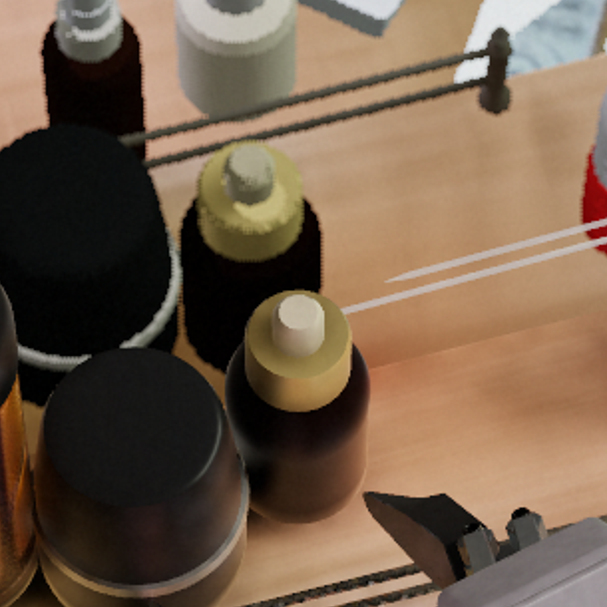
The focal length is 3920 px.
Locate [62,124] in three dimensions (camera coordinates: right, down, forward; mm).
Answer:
(-64, -47, 1039)

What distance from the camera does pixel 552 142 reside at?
44.19 inches

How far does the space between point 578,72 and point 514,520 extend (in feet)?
0.499

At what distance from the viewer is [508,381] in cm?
121.5

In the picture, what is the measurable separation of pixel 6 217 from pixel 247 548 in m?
0.163

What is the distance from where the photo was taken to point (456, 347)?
122.0cm

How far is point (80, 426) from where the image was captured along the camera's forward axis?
1114 millimetres

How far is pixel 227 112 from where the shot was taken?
1.057 metres

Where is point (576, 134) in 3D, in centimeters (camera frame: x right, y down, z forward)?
(7.8, -4.8, 112.2)

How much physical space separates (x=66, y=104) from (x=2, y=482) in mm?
130

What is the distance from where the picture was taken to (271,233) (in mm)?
1123

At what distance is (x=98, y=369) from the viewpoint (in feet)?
3.685

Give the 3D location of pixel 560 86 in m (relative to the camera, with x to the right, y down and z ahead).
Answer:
(0.072, -0.061, 1.096)

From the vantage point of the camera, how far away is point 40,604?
1.178m

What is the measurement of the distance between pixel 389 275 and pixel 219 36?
0.532ft

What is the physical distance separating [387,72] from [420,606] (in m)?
0.193

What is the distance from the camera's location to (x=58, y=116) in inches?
40.74
